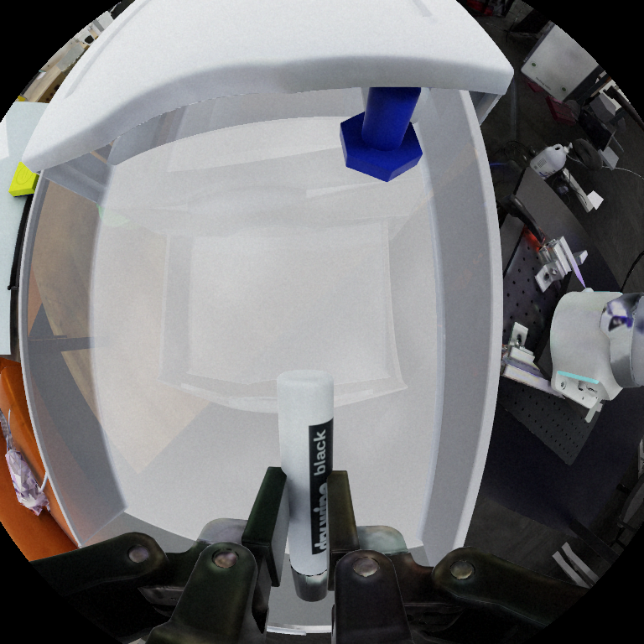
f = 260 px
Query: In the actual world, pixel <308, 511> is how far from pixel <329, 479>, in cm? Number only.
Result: 1.5
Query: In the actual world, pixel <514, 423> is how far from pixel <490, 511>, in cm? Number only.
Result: 136.5
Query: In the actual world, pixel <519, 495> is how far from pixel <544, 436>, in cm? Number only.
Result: 14.6
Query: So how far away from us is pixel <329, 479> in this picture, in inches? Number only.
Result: 2.9
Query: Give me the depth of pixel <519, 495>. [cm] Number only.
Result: 34.5
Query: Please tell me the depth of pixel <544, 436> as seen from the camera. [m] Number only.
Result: 0.334
